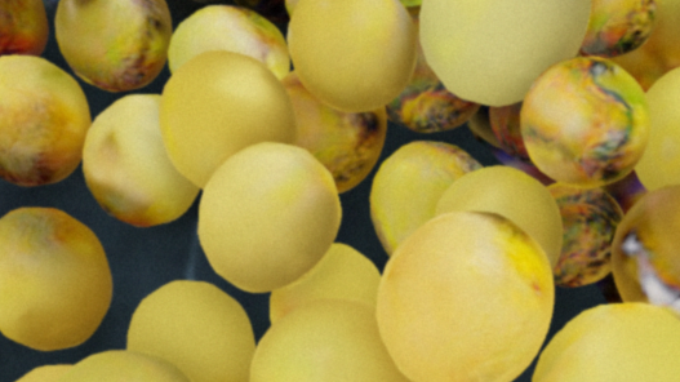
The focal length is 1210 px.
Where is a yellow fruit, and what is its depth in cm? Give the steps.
Location: (363, 35)
Endpoints: (288, 45), (416, 45)
Span in pixels = 416 - 288 = 128 px
Real span ≈ 2.9 cm
Distance = focal length · real span / span in pixels = 1210 · 2.9 / 128 = 27.4 cm
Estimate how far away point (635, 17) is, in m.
0.26
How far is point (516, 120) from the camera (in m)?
0.28
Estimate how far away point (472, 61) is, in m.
0.26
